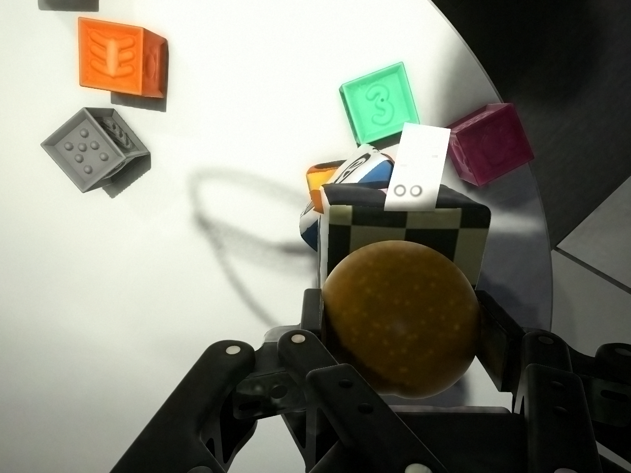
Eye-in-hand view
**Which would the camera see as farther away: the pink cube at x=492, y=138 or the round fruit?**
The pink cube.

**How wide is the grey cube at x=85, y=141 where the fingers would close on it? Report lengths in millimetres.**
Roughly 76 millimeters.

**The round fruit at x=392, y=290 is how far from the grey cube at x=85, y=141? Report lengths in millimetres.**
Roughly 343 millimeters.

